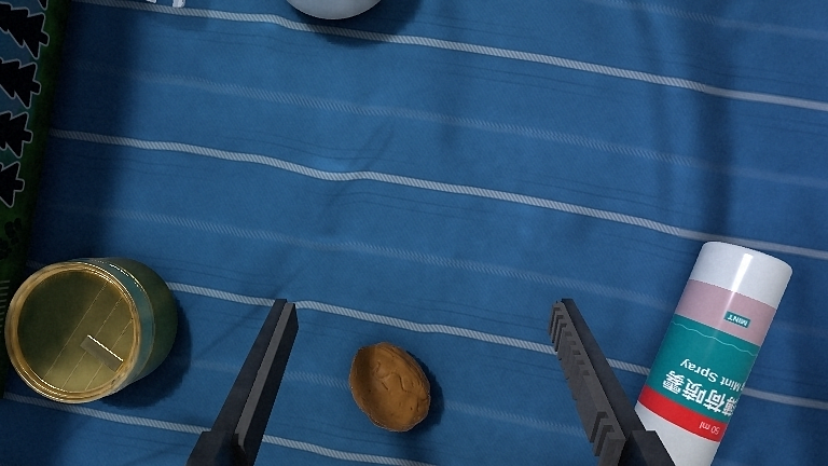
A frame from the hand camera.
State the gripper-frame displacement from the fingertips to the spray bottle near (x=721, y=318). Give it in centimetres.
12.4 cm to the right; 2.2 cm down; 2.5 cm forward
State the gripper-frame displacement from the fingertips to the brown walnut near (x=380, y=365). Give it in centimetres.
1.8 cm to the left; 4.6 cm down; 2.3 cm forward
State the gripper-frame displacement from the fingertips to the surface at (x=281, y=170). Give it in centimetres.
6.9 cm to the left; 1.7 cm up; 9.2 cm forward
Along the tool's pointing axis, how far past the tip is the gold round tin near (x=143, y=276)? Give it in centimetres.
5.9 cm
